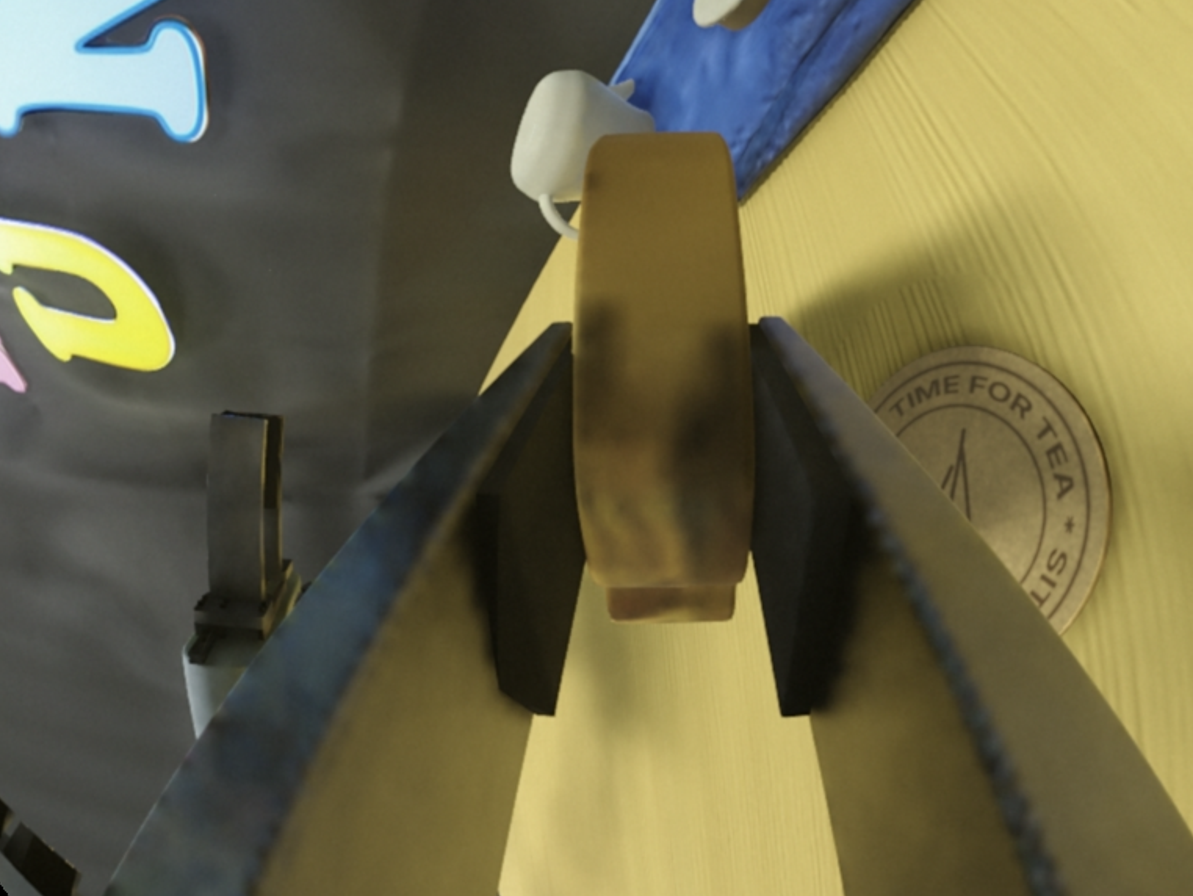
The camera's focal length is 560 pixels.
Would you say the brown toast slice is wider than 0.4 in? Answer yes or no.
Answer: Yes
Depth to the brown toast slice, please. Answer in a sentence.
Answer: That's 3.0 in.
